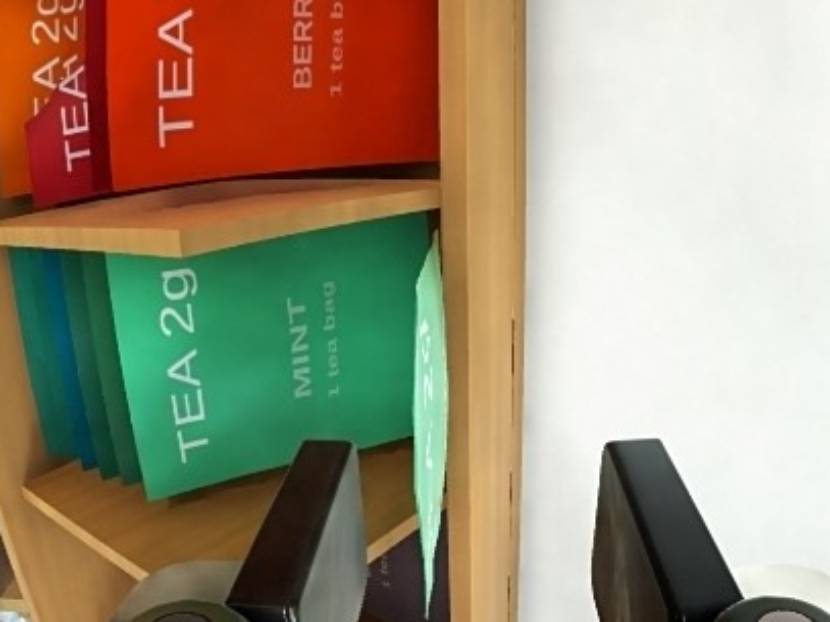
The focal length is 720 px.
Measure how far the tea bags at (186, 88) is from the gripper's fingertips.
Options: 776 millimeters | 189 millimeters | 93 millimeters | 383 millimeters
93 millimeters
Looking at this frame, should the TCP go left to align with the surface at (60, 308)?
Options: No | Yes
Yes
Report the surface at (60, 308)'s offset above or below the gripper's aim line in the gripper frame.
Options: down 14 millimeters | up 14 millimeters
up 14 millimeters
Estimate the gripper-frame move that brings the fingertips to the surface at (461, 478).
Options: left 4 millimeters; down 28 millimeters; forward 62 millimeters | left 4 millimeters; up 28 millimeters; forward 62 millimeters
left 4 millimeters; down 28 millimeters; forward 62 millimeters
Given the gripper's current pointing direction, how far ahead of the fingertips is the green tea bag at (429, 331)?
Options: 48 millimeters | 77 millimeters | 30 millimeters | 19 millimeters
30 millimeters
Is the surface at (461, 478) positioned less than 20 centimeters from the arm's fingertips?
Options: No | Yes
Yes
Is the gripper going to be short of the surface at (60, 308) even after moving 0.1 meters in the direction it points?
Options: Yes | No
No
